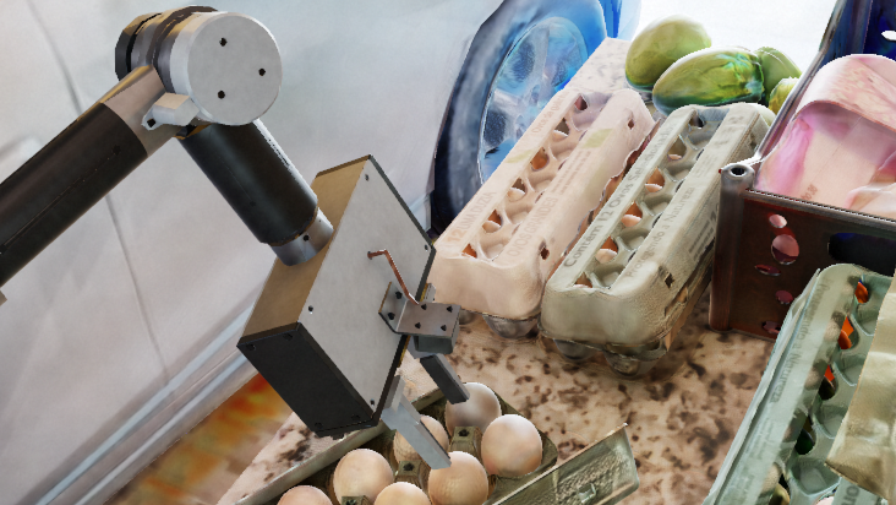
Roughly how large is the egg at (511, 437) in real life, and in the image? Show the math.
True span ~ 4.4 cm
Edge pixels: (511, 414), (511, 476)
Span in pixels = 476 - 414 = 62 px
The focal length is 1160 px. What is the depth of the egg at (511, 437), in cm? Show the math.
Depth = focal length * true span / span in pixels = 1160 * 4.4 / 62 = 82.3 cm
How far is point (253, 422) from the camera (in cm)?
230.8
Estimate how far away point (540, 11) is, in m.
2.32
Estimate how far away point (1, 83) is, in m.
1.42
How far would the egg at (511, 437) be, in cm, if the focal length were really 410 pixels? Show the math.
Depth = focal length * true span / span in pixels = 410 * 4.4 / 62 = 29.1 cm
